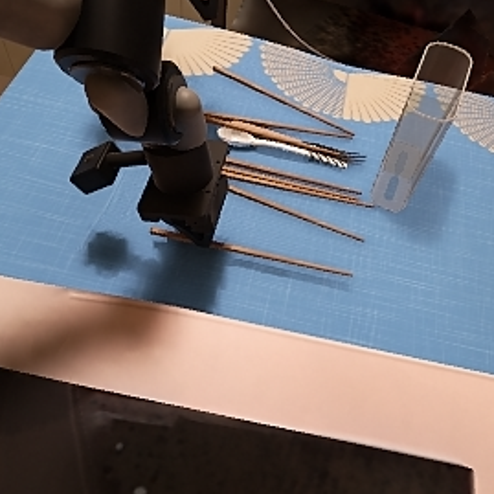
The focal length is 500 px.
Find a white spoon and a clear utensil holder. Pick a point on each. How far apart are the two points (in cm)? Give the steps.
White spoon: at (224, 133), depth ≈ 65.5 cm
Clear utensil holder: at (415, 118), depth ≈ 52.1 cm
Difference in the image plane ≈ 22.0 cm
Depth difference = 65.5 - 52.1 = 13.4 cm
Total distance = sqrt(difference in the image plane^2 + depth difference^2) = sqrt(22.0^2 + 13.4^2) = 25.8 cm
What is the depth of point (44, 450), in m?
0.386
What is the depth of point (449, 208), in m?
0.660
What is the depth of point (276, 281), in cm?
56.2
